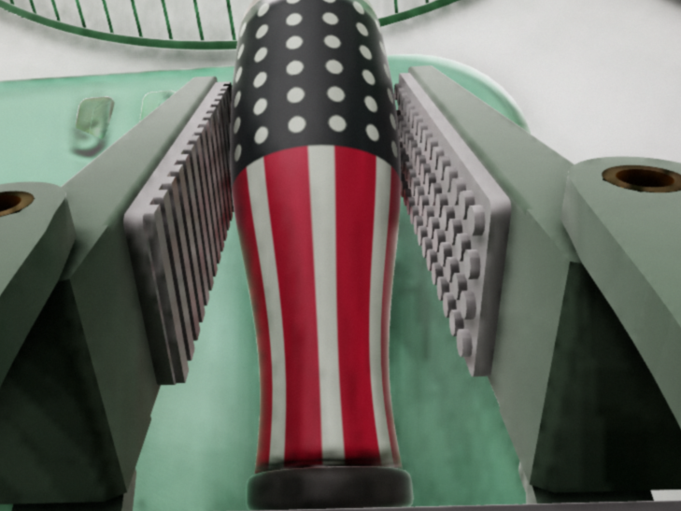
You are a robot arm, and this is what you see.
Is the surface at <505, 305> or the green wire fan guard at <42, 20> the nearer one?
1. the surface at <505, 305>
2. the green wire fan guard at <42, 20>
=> 1
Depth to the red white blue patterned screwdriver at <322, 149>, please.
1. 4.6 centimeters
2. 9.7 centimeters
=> 2
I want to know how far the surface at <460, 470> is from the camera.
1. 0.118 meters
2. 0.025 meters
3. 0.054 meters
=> 1
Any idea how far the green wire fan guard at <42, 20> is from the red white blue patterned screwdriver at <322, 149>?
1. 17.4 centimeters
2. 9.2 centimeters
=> 1
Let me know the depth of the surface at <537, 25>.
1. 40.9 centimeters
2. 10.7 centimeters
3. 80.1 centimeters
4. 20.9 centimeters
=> 4
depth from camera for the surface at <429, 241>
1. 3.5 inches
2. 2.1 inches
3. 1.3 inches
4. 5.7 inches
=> 1
